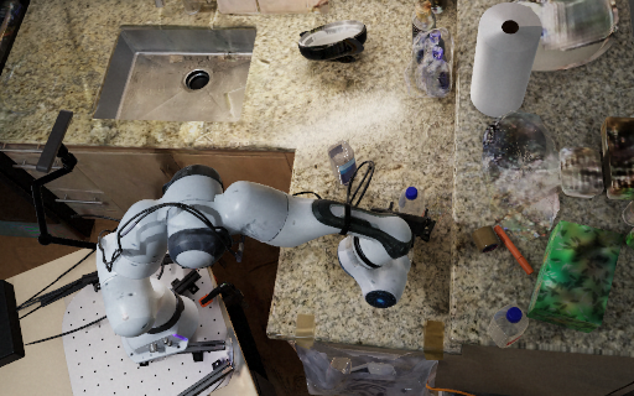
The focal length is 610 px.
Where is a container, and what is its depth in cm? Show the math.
Location: (586, 166)
Edge pixels: (580, 147), (583, 197)
Size in the image = sqrt((583 - 580)^2 + (197 - 147)^2) = 50 px
Physical size ≈ 12.8 cm
Distance = focal length * physical size / size in the image = 610 * 12.8 / 50 = 156.2 cm
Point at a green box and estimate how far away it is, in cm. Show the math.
Location: (564, 288)
Edge pixels: (562, 326), (587, 226)
Size in the image = sqrt((587 - 562)^2 + (326 - 226)^2) = 103 px
Physical size ≈ 23.6 cm
Distance = focal length * physical size / size in the image = 610 * 23.6 / 103 = 139.8 cm
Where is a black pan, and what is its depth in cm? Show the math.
Location: (315, 48)
Edge pixels: (298, 41), (365, 41)
Size in the image = 365 - 298 = 67 px
Physical size ≈ 21.7 cm
Distance = focal length * physical size / size in the image = 610 * 21.7 / 67 = 197.6 cm
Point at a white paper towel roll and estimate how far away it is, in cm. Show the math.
Location: (510, 62)
Edge pixels: (475, 52), (532, 66)
Size in the image = sqrt((532 - 475)^2 + (66 - 52)^2) = 59 px
Physical size ≈ 14.0 cm
Distance = focal length * physical size / size in the image = 610 * 14.0 / 59 = 144.7 cm
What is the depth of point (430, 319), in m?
1.571
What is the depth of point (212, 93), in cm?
217.4
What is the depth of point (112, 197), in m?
2.437
